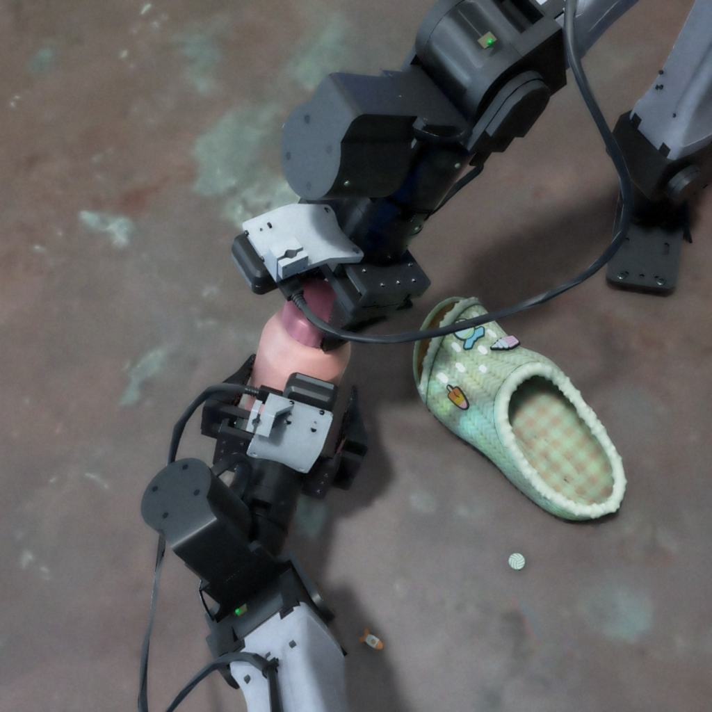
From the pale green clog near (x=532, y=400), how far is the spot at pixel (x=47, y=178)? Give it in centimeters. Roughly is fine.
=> approx. 67 cm
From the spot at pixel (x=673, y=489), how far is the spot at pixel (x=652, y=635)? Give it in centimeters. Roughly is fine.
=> approx. 14 cm
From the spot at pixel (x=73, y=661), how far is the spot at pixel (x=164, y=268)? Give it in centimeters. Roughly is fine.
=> approx. 44 cm
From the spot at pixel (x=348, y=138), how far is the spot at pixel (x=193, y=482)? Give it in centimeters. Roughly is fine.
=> approx. 26 cm
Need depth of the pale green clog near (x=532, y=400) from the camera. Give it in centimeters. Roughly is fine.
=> approx. 79 cm
